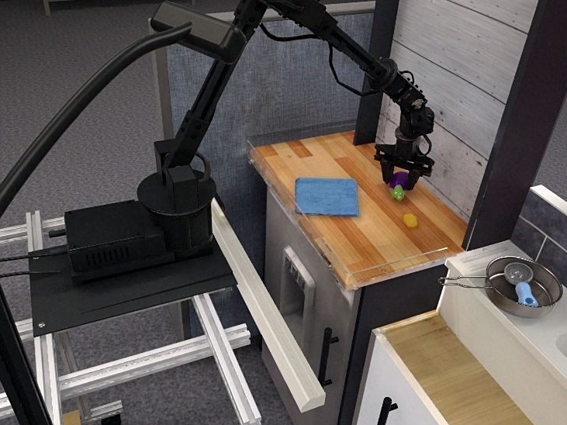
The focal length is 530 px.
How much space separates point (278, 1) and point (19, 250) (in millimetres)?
1387

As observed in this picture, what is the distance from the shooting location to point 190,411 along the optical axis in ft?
4.03

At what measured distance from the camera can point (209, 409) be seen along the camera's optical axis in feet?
4.05

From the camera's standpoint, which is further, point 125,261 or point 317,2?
point 125,261

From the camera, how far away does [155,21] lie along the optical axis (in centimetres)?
45.0

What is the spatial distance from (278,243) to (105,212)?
0.39 m

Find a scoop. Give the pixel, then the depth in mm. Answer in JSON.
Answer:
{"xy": [521, 271], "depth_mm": 746}

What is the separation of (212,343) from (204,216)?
0.18 m

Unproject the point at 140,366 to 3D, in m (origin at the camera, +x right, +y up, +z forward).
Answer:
(-0.170, -0.182, 0.626)

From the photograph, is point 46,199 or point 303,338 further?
point 46,199

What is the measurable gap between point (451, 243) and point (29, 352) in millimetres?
1088

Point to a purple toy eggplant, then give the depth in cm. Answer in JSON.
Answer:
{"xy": [397, 188], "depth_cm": 88.5}

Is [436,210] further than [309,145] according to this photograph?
No

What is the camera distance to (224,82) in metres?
0.65

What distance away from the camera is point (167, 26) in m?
0.44

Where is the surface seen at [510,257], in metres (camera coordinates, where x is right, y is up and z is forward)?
(0.319, -0.063, 0.746)

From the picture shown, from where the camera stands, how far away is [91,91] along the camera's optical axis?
1.232ft

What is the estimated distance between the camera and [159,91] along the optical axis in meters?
0.92

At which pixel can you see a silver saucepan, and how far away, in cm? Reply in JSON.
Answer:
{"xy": [495, 284], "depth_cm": 74.0}

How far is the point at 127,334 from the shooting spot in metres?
1.40

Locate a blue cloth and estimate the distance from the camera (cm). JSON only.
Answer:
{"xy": [330, 202], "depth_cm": 87.5}
